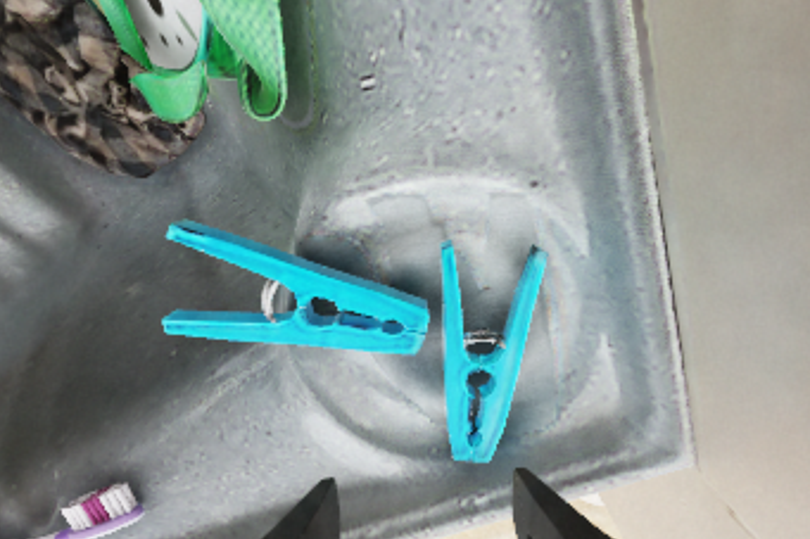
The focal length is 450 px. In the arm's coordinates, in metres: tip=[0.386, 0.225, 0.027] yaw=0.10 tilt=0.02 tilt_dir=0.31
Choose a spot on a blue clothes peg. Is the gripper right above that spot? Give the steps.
Blue clothes peg: pixel (500, 392)
Where the gripper would land: (418, 366)
Offset right in the picture ≈ 0.029 m
Offset up in the picture ≈ -0.007 m
Picture right, in the arm's axes = (cos(yaw), sin(yaw)) = (cos(0.10), sin(0.10)) = (0.995, 0.100)
Picture up, in the arm's axes = (-sin(yaw), cos(yaw)) = (-0.100, 0.995)
Move = offset right × picture right + offset up × picture up = 0.029 × (0.995, 0.100) + (-0.007) × (-0.100, 0.995) = (0.030, -0.004) m
Goal = tip + move = (0.386, 0.225) + (0.030, -0.004) = (0.416, 0.221) m
Length of the move = √(0.030² + (-0.004)²) = 0.030 m
Lined up (within 0.02 m)? 0.030 ≥ 0.02, so no
